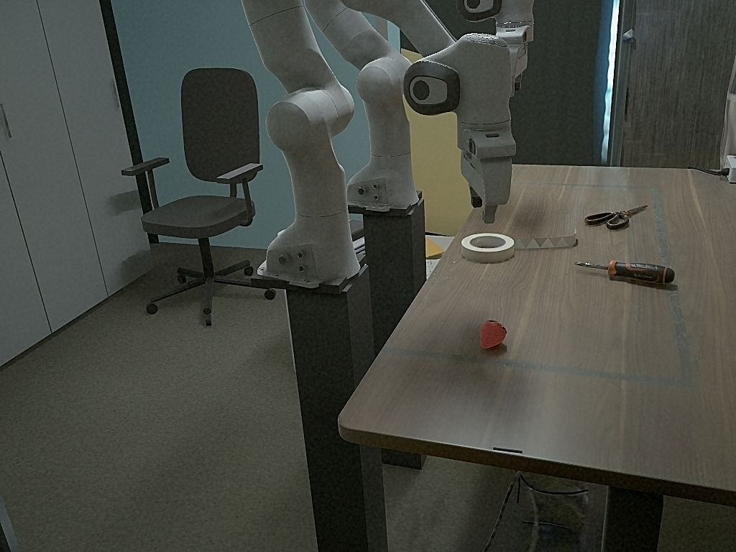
Q1. Quick one: depth of the white tape at [507, 245]? Measure in cm. Answer in JSON.
A1. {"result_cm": 150}

Q2. Quick one: depth of the red toy fruit at [497, 331]? Measure in cm. Answer in JSON.
A2. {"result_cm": 112}

Q3. Quick one: depth of point [678, 379]? Measure in cm. Answer in JSON.
A3. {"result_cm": 102}

Q4. Quick one: depth of point [252, 535]? Measure in cm. Answer in JSON.
A4. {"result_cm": 196}

